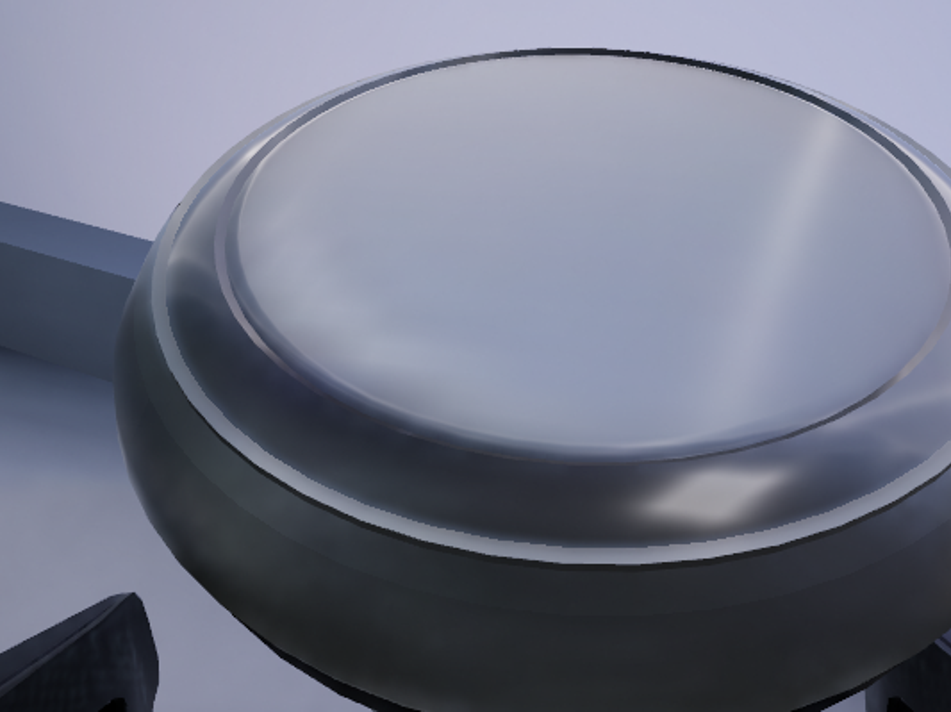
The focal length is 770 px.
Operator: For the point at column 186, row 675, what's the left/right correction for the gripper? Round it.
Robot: Roughly 10 cm to the left for the point at column 186, row 675.
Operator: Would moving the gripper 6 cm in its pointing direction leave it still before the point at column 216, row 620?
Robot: Yes
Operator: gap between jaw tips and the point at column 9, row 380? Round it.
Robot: 30 cm in a straight line.
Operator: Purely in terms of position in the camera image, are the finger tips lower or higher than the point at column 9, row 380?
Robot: The finger tips are lower in the camera image.
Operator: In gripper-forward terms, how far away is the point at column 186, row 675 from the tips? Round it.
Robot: Estimated 9 cm.
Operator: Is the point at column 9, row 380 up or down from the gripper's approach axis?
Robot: In the tool frame, pointing straight at the point at column 9, row 380 requires the gripper to move down.
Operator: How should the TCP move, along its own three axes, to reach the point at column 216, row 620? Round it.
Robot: In the gripper's frame, the offset from the fingertips to the point at column 216, row 620 is 9 cm to the left, 10 cm down and 11 cm forward.
